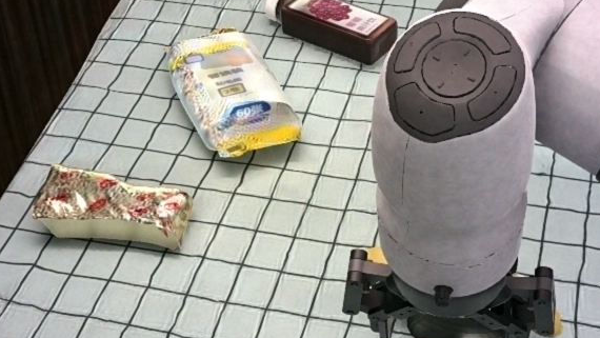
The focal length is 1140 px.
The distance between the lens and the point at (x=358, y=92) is 48.1 inches.
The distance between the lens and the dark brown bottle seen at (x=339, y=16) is 50.0 inches.
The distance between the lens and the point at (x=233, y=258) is 40.6 inches.
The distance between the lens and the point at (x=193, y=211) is 42.6 inches.
